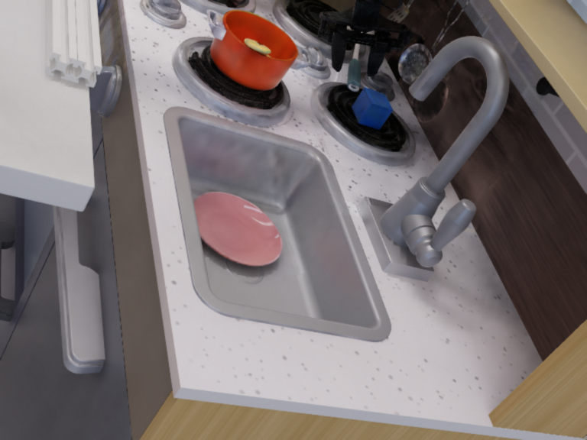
1. Quick sanity check: the spot at pixel <1, 411> more than 30 in out from the camera?
yes
2. From the viewpoint of this shot, is the silver utensil located at <400, 67> under 20 in away?
no
3. Check if the tap lever located at <455, 223> is closer to camera than the spot at pixel <283, 363>.
no
4. I need to know: is the teal handled utensil located at <356, 78> nearer the camera than the orange pot located at <245, 73> is?
no
5. I wonder if the blue cube located at <371, 111> is further away from the camera than the tap spout located at <419, 88>.
yes
6. In this picture, how far from the camera is the pink plate located at <233, 229>?
approximately 33.0 in
